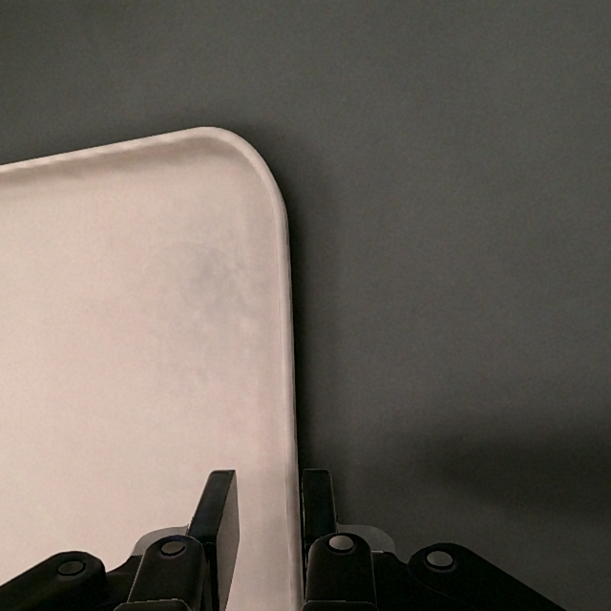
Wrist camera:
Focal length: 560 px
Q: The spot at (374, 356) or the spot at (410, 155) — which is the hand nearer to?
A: Looks like the spot at (374, 356).
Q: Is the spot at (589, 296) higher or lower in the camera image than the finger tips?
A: The spot at (589, 296) is higher in the camera image.
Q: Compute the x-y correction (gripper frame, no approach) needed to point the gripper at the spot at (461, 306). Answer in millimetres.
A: Move the gripper 54 mm right and 53 mm up.
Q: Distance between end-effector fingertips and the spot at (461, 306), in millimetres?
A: Something like 77 mm.
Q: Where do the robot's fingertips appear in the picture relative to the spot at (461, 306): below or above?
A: The robot's fingertips appear below the spot at (461, 306) in the picture.
